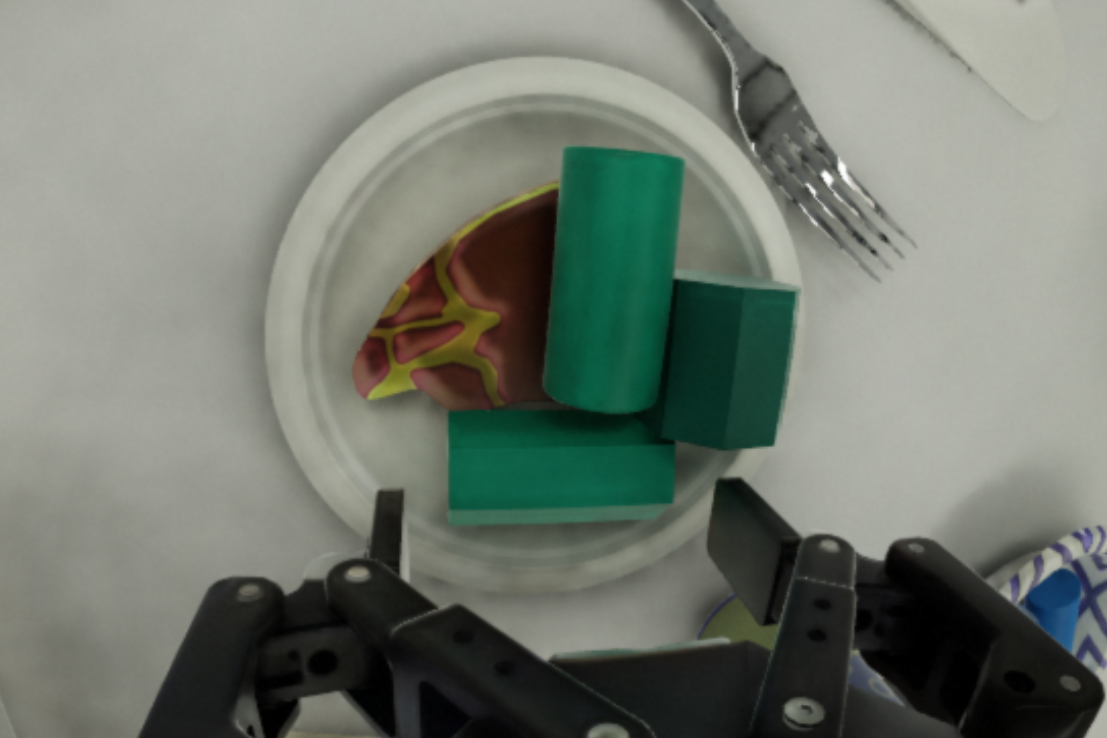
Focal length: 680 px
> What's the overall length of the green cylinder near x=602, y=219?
6.0 cm.
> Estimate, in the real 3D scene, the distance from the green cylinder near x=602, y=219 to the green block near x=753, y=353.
4.9 cm.
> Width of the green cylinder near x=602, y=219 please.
2.8 cm.
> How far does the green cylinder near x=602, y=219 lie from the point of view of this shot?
14.2 cm.
